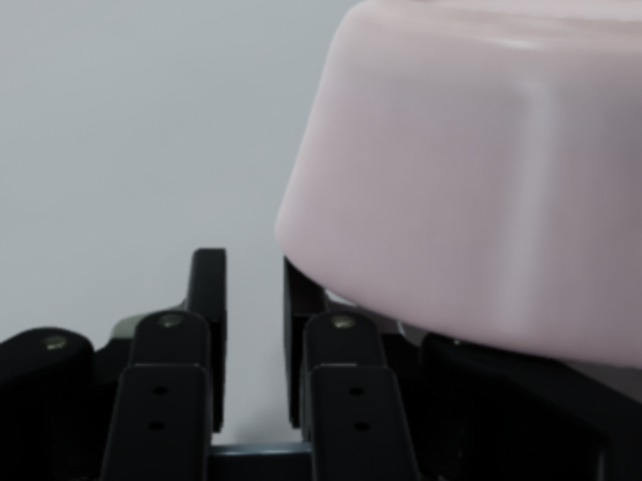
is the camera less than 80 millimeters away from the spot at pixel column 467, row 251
Nope.
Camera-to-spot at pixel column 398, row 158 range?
168 millimeters.
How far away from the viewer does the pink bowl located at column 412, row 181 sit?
166 millimeters.
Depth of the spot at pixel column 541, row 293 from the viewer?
156 millimeters.
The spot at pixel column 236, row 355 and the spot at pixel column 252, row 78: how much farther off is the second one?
98 millimeters.
